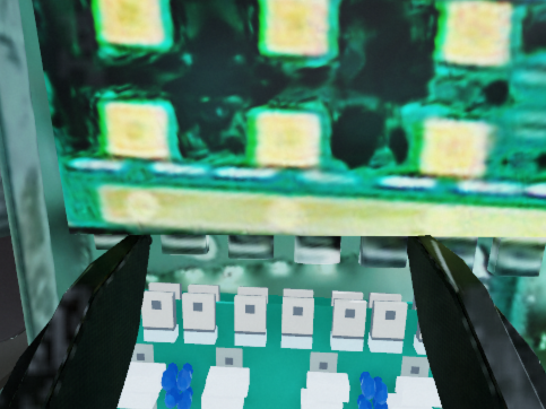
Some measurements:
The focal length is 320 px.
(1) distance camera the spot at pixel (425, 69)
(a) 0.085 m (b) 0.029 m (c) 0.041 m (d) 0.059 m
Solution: a
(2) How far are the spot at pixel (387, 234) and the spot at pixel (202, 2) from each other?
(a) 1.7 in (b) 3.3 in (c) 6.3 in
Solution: b
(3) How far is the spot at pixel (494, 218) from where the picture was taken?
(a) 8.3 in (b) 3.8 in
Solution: b
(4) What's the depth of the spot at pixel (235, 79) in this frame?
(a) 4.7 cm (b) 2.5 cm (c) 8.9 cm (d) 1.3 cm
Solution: c
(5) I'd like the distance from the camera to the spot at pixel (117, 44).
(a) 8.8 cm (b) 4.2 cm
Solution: a
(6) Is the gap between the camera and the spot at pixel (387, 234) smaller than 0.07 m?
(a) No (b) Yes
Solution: a
